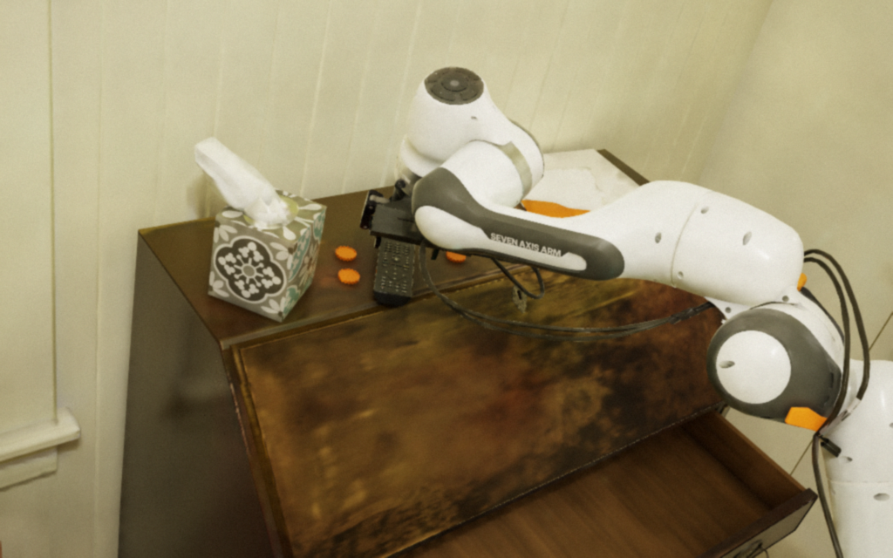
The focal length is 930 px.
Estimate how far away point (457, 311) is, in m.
1.067
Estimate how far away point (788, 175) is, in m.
2.123
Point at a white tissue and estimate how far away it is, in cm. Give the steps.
Pixel: (242, 189)
Endpoints: (194, 146), (256, 199)
Size in the image = √((256 − 194)² + (199 − 146)²) = 82 px
Physical size ≈ 10.2 cm
Distance = focal length × physical size / size in the image = 930 × 10.2 / 82 = 115.7 cm
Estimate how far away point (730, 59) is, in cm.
210.5
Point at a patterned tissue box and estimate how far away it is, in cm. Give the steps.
Pixel: (271, 274)
Endpoints: (212, 242), (316, 262)
Size in the image = √((316 − 212)² + (262 − 242)²) = 106 px
Physical size ≈ 14.6 cm
Distance = focal length × physical size / size in the image = 930 × 14.6 / 106 = 128.1 cm
